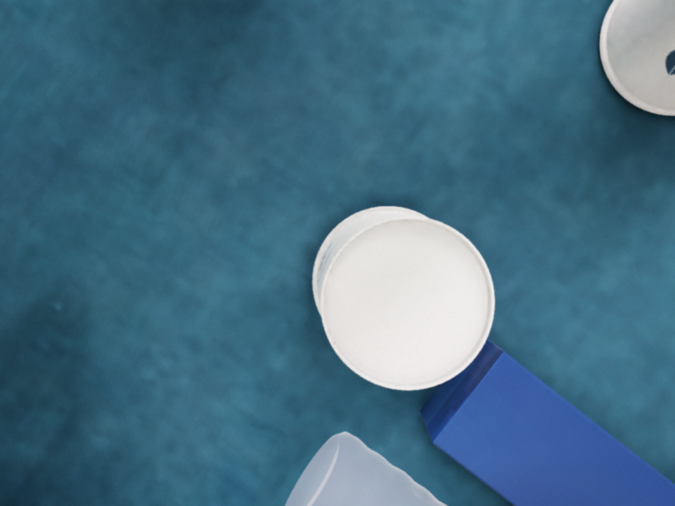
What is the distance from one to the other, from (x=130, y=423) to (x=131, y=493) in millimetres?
38

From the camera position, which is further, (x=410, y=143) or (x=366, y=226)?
(x=410, y=143)

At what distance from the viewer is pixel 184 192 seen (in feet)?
0.776

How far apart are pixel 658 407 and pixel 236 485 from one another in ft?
0.742

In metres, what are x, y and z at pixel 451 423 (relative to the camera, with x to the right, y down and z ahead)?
(0.050, 0.075, 0.194)

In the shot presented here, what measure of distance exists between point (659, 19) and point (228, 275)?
9.14 inches

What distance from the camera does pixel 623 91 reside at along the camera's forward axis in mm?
223

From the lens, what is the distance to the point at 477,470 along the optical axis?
194 mm

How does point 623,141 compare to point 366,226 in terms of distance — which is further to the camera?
point 623,141

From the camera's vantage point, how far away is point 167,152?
0.237m

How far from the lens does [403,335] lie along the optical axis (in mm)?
138

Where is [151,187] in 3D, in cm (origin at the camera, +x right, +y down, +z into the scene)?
(-10.0, -3.5, 23.7)

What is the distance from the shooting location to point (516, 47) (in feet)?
0.750

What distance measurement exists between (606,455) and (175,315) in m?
0.217

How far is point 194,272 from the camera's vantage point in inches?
9.34

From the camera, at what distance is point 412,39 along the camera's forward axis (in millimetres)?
230

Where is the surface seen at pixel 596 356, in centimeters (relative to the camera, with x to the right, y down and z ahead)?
(13.5, 5.4, 22.9)

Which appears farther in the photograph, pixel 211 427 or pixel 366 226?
pixel 211 427

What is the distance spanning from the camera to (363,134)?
0.232 meters

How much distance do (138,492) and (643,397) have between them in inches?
10.79

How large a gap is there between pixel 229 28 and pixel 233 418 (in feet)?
0.686
